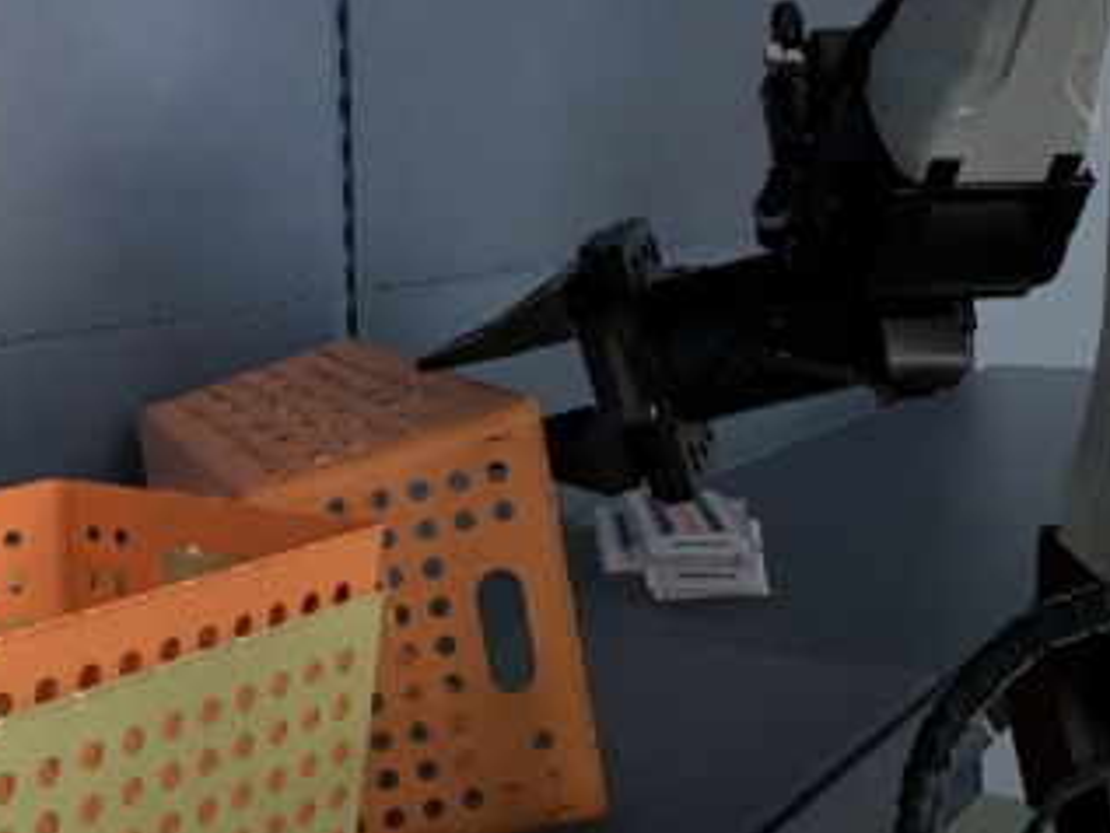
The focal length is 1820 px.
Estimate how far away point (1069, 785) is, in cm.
40.4
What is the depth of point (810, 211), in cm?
60.6
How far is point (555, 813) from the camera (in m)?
0.69
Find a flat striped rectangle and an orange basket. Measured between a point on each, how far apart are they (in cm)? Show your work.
Flat striped rectangle: at (688, 533), depth ≈ 104.2 cm
Orange basket: at (558, 687), depth ≈ 68.7 cm
Gap across the image ≈ 9.4 cm
Depth gap = 104.2 - 68.7 = 35.5 cm
Distance = √(gap across the image² + depth gap²) = √(9.4² + 35.5²) = 36.7 cm
